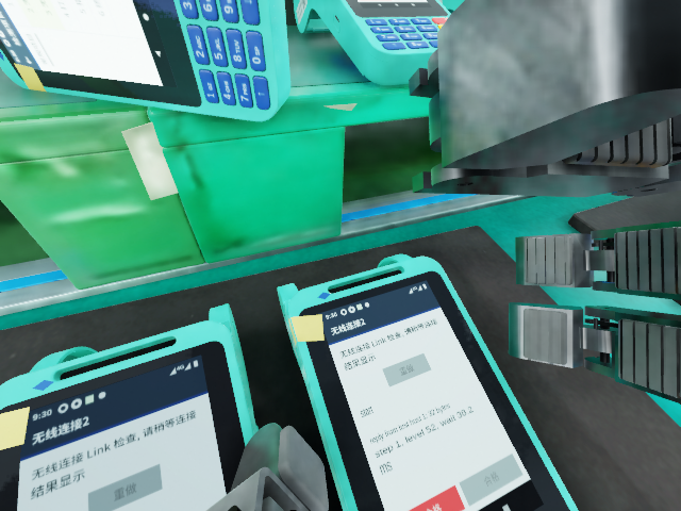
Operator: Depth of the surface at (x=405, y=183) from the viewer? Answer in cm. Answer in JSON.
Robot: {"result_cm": 32.5}
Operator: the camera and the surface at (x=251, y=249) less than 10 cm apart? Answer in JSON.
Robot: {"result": false}
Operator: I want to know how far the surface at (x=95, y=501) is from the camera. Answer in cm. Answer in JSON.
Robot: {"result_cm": 8.8}
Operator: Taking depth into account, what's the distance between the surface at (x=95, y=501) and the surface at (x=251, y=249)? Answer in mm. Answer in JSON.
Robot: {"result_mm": 161}
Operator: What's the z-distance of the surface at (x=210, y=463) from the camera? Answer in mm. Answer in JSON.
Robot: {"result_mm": 96}
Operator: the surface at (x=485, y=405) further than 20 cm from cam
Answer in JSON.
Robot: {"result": false}
